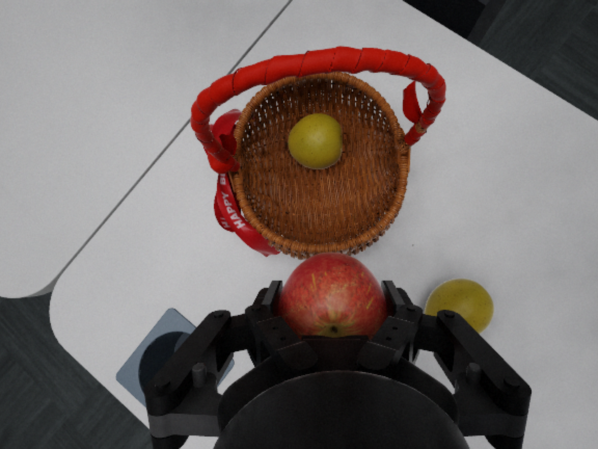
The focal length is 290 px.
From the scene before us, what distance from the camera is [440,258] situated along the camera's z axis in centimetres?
32.4

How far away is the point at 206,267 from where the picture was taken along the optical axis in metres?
0.362

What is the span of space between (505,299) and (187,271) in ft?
1.206

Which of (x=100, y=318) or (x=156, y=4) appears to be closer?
(x=100, y=318)

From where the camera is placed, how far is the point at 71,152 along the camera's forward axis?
409 millimetres

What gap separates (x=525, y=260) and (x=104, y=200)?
51.1 cm

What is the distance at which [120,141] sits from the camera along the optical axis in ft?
1.316

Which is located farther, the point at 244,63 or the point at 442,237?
the point at 244,63

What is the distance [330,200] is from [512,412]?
0.271 meters

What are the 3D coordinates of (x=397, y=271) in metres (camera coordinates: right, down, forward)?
(0.115, 0.054, 0.329)

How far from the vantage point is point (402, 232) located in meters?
0.334

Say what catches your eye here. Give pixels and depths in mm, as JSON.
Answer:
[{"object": "yellow green fruit", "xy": [303, 142], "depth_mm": 301}, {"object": "brown wicker basket", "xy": [321, 202], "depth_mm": 348}]

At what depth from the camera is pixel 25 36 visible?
0.444 metres

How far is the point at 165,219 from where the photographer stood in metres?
0.378

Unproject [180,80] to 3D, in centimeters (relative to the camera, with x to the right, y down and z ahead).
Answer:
(-15.3, -18.9, 40.2)

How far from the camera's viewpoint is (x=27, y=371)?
1189 millimetres

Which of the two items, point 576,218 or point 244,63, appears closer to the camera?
point 576,218

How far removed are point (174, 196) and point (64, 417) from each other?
1256mm
